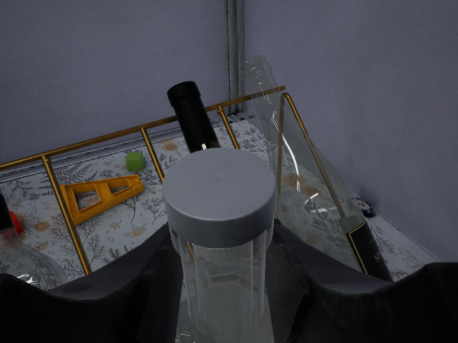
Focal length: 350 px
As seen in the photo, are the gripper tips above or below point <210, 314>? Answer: The gripper tips appear above point <210, 314> in the photo.
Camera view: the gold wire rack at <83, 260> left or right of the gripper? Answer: Hmm, left.
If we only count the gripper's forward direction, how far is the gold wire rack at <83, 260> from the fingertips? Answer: Roughly 55 mm.
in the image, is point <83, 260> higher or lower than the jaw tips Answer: In the image, point <83, 260> appears lower than the jaw tips.
